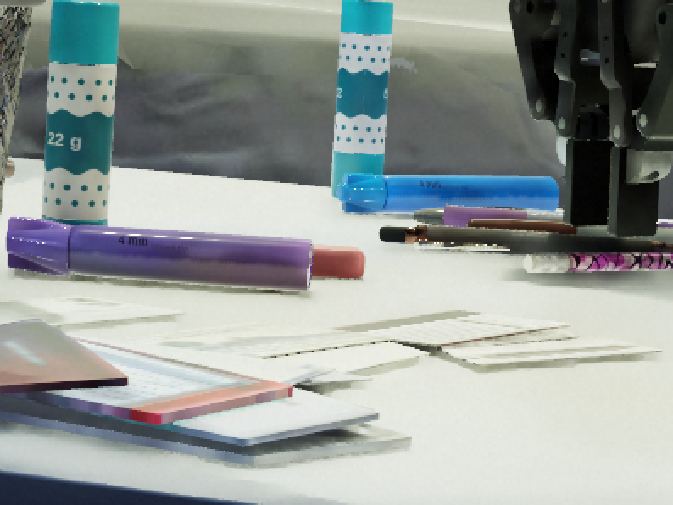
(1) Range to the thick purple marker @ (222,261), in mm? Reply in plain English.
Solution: Estimated at 977 mm.
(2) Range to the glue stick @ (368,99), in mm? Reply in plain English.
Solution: Estimated at 1330 mm.
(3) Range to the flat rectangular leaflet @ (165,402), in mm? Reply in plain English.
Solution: Estimated at 685 mm.
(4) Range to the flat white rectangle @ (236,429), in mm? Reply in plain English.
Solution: Estimated at 669 mm.
